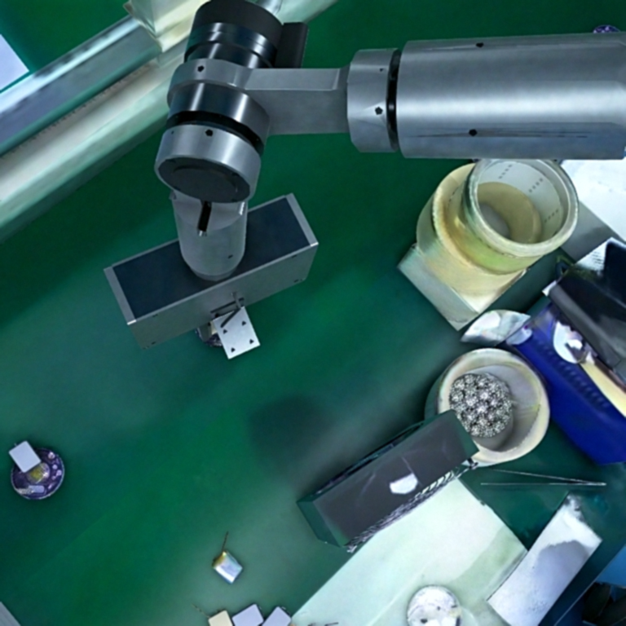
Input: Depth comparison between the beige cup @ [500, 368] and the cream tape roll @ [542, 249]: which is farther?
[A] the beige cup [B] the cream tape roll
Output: A
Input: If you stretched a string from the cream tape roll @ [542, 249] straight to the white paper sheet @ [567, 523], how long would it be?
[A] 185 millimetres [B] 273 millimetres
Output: B
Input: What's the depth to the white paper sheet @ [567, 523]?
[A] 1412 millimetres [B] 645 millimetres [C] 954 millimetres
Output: B
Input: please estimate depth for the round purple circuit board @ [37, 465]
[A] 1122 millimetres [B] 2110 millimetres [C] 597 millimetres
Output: C
